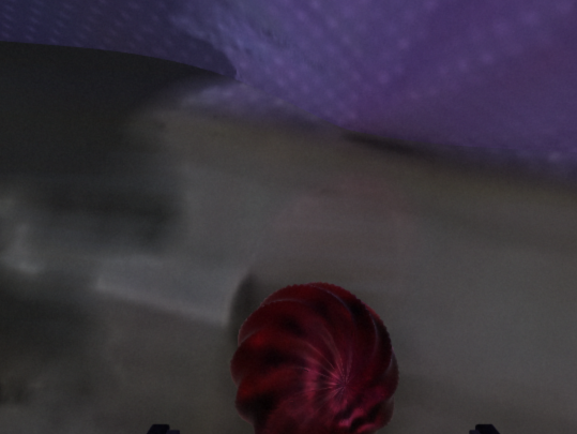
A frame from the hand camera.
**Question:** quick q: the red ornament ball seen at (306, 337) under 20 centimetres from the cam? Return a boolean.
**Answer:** true

